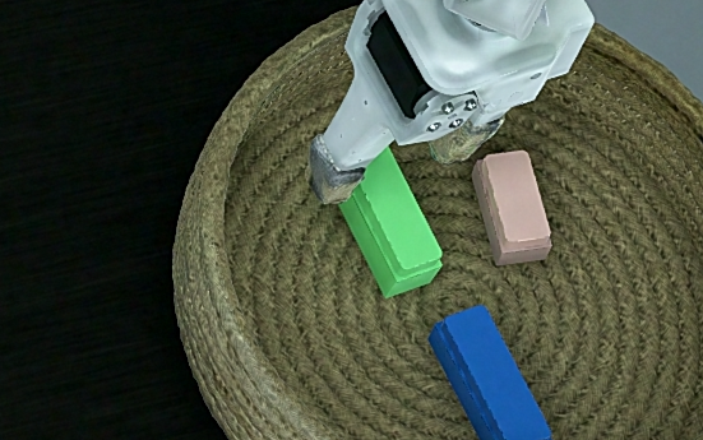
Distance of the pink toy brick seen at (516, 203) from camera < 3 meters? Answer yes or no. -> yes
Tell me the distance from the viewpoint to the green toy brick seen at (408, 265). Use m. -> 1.24 meters
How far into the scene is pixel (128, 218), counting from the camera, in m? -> 1.25 meters
